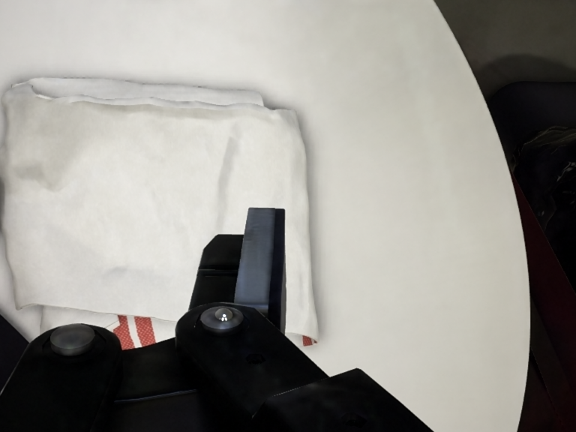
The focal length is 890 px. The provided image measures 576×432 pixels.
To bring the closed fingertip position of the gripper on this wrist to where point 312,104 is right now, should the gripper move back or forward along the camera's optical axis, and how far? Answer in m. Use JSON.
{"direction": "forward", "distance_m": 0.329}

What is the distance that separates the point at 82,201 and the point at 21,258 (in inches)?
2.13

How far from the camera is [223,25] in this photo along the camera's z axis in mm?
475

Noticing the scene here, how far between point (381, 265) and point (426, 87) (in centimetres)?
11.4

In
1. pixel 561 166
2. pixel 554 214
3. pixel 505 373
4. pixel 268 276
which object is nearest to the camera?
pixel 268 276

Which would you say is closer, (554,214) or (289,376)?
(289,376)

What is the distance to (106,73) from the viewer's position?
1.590 ft

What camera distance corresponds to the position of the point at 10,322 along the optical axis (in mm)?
553

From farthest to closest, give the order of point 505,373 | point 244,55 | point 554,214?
point 554,214 > point 505,373 > point 244,55

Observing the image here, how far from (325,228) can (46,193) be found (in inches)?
6.47

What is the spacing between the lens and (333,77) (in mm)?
490

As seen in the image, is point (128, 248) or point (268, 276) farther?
point (128, 248)

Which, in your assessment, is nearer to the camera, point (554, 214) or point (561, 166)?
point (561, 166)

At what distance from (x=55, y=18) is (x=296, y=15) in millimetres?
129

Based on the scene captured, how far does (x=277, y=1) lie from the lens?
47.0 cm

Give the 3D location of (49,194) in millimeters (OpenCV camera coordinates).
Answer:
(-138, -12, 508)

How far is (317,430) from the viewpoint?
0.089 metres

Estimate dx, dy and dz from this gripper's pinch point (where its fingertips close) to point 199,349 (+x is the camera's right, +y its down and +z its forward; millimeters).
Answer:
(-46, 12, -58)

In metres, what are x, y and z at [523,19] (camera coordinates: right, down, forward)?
(0.324, -0.271, 1.232)

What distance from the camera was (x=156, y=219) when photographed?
516 mm

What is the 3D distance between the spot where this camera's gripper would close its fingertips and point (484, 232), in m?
0.377

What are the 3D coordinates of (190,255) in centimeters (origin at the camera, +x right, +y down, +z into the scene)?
(-5.8, 2.4, 52.8)

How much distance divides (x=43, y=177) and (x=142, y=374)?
0.410 meters

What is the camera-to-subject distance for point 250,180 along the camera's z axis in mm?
506

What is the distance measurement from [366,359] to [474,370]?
7.1 centimetres

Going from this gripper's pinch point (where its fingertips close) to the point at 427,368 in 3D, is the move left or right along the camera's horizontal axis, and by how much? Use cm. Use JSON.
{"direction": "right", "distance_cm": 5.5}

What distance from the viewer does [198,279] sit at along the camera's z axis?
137 mm
